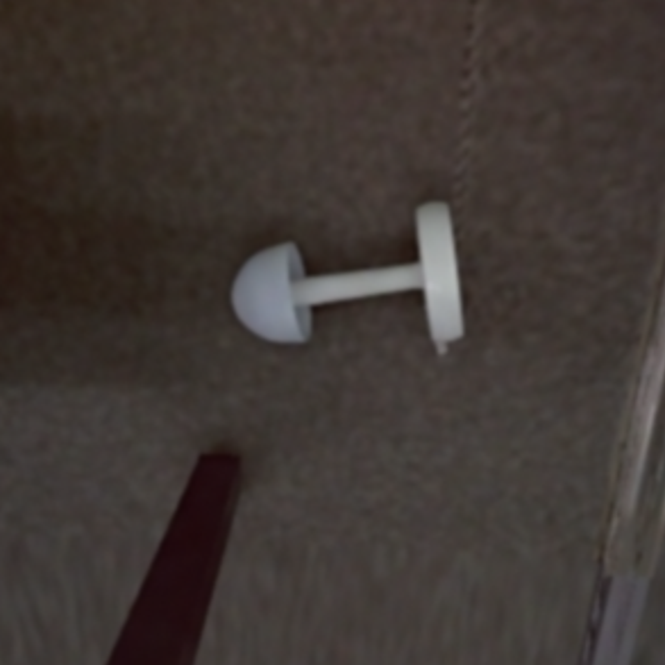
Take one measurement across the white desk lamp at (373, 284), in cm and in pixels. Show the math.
Actual span ≈ 19.7 cm
Opposite edges: (232, 300), (458, 275)
Apparent span = √((458 - 232)² + (300 - 275)²) = 227 px
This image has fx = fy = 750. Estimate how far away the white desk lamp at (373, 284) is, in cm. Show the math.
Distance = focal length · actual span / apparent span = 750 · 19.7 / 227 = 65.1 cm
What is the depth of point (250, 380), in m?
0.745
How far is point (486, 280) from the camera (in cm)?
72.0
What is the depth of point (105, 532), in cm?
79.4
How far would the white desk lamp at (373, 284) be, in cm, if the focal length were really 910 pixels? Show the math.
Distance = focal length · actual span / apparent span = 910 · 19.7 / 227 = 79.0 cm
